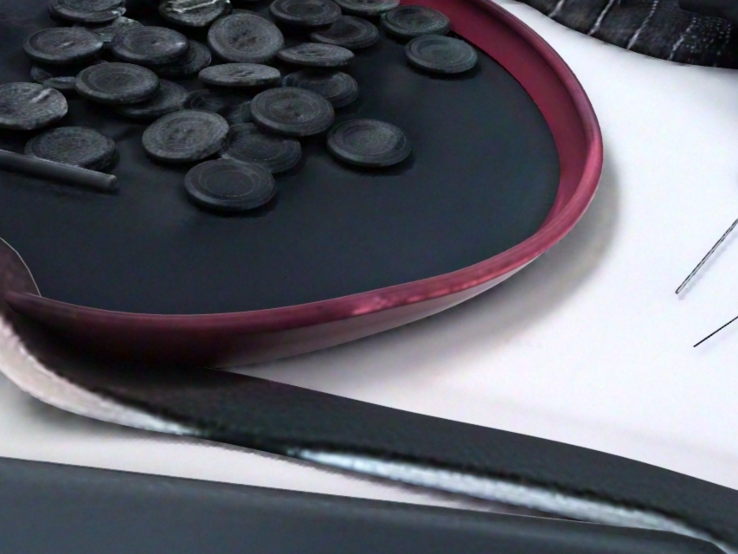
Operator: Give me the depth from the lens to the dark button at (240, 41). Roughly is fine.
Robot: 37 cm.
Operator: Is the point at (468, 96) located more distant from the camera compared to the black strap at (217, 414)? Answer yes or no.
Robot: Yes.
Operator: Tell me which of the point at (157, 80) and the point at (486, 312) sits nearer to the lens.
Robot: The point at (486, 312).
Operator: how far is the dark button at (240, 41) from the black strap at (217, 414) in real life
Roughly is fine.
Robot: 17 cm.
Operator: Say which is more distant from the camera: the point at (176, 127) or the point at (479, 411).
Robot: The point at (176, 127).
